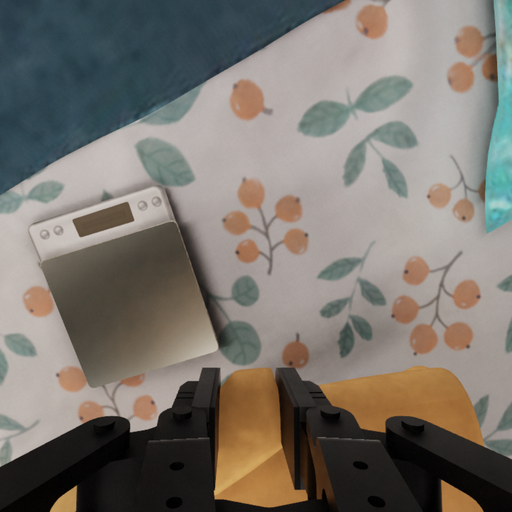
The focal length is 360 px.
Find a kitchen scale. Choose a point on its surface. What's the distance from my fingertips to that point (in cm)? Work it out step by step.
Where the fingertips would meet: at (248, 401), depth ≈ 12.8 cm
Kitchen scale: at (95, 253), depth ≈ 24.2 cm
Ahead = object depth - fingertip depth = 24.2 - 12.8 = 11.4 cm
Right of the fingertips ≈ -9.8 cm
Down from the fingertips ≈ -4.5 cm
Distance = √(ahead² + right² + down²) = √(11.4² + (-9.8)² + (-4.5)²) = 15.7 cm
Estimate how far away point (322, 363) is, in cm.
27.1
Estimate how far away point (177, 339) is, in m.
0.251
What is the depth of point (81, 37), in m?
0.241
